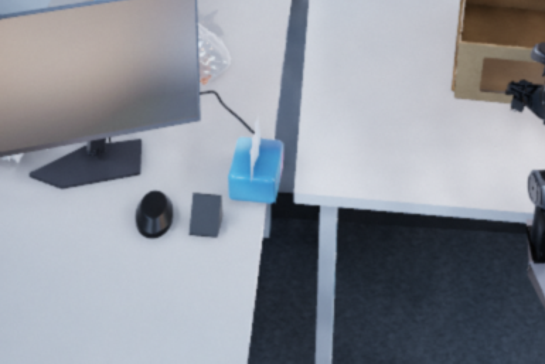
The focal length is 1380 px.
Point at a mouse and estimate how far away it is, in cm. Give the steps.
Pixel: (156, 208)
Opposite edges: (138, 230), (169, 199)
Span in pixels = √((169 - 138)² + (230 - 199)²) = 44 px
True span ≈ 8.0 cm
Depth = focal length × true span / span in pixels = 1380 × 8.0 / 44 = 250.9 cm
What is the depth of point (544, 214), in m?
2.36
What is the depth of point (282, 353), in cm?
318.4
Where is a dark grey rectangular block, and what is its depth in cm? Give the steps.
Pixel: (201, 214)
Opposite edges: (204, 236), (208, 194)
Span in pixels = √((208 - 204)² + (236 - 194)²) = 42 px
True span ≈ 7.3 cm
Depth = focal length × true span / span in pixels = 1380 × 7.3 / 42 = 239.9 cm
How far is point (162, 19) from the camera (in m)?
2.34
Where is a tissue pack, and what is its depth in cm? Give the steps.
Pixel: (251, 157)
Opposite edges: (233, 156), (283, 165)
Span in pixels = √((283 - 233)² + (165 - 156)²) = 51 px
True span ≈ 9.7 cm
Depth = focal length × true span / span in pixels = 1380 × 9.7 / 51 = 262.5 cm
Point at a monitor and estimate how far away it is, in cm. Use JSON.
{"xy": [72, 55], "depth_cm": 232.1}
